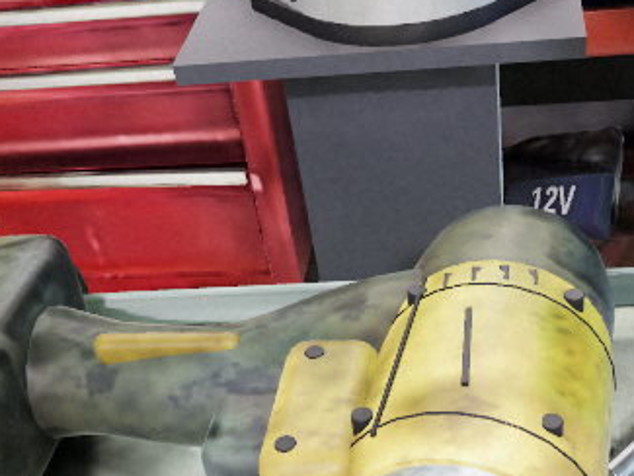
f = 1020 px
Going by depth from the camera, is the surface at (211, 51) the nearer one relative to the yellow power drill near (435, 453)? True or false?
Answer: False.
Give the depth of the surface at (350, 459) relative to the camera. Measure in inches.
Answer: Around 10.1 inches.
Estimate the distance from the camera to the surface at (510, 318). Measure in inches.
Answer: Around 10.7 inches.
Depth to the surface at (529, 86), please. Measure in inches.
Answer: Around 68.5 inches.
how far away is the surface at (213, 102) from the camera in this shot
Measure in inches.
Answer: Around 50.4 inches.
